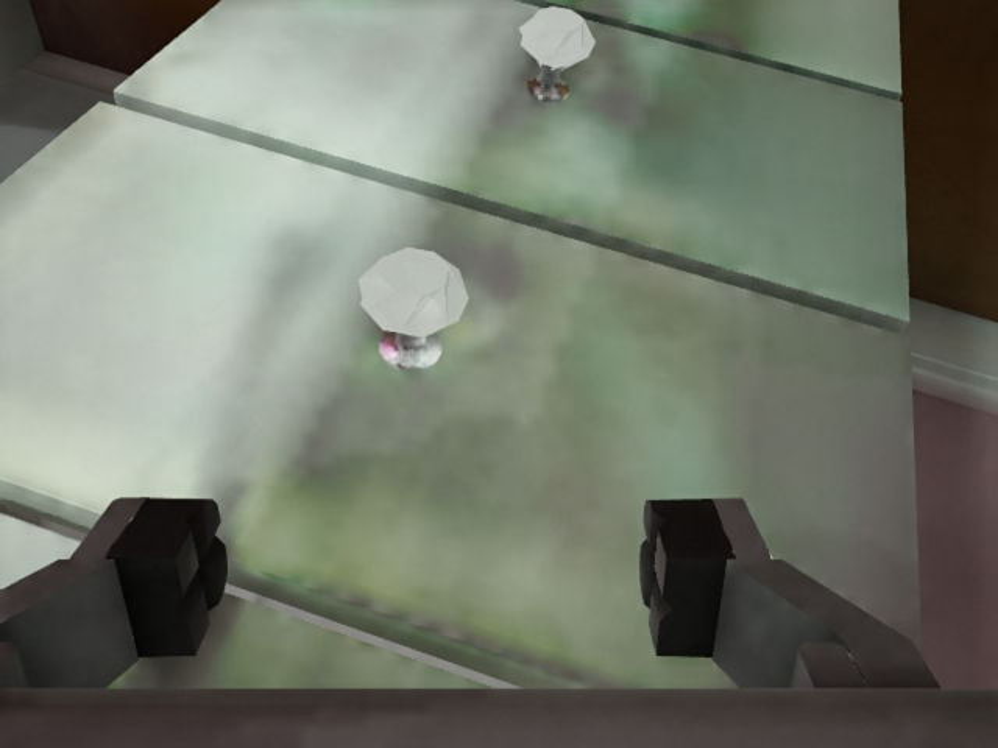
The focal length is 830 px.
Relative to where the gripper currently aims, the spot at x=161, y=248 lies 3.4 inches left and 0.4 inches up.
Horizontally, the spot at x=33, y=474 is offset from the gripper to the left.
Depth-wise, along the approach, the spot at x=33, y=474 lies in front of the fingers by 2.0 inches.
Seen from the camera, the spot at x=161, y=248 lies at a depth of 9.5 inches.
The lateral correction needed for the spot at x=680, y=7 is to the right.
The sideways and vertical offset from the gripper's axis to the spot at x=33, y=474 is 3.7 inches left and 0.9 inches down.
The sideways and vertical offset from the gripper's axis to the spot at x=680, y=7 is 3.7 inches right and 2.6 inches up.
